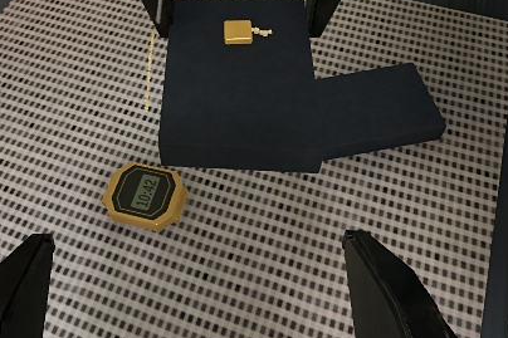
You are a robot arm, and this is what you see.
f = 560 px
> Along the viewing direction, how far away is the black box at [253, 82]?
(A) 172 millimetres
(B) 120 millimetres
(A) 172 millimetres
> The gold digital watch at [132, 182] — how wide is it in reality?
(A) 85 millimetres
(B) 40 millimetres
(B) 40 millimetres
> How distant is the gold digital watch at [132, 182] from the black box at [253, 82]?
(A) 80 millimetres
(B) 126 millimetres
(B) 126 millimetres
